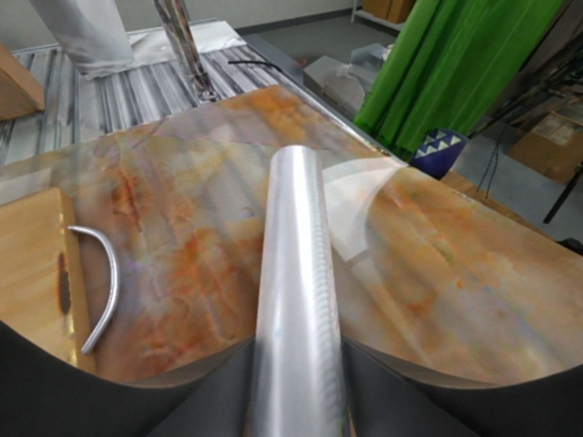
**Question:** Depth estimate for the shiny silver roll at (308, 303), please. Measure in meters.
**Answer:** Looks like 0.088 m.

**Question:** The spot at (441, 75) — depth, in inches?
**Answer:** 41.7 in, roughly.

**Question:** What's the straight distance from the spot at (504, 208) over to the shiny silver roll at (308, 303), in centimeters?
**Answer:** Estimated: 156.6 cm.

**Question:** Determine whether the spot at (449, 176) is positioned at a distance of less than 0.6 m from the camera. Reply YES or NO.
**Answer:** NO.

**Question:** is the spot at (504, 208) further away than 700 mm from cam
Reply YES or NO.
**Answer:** YES.

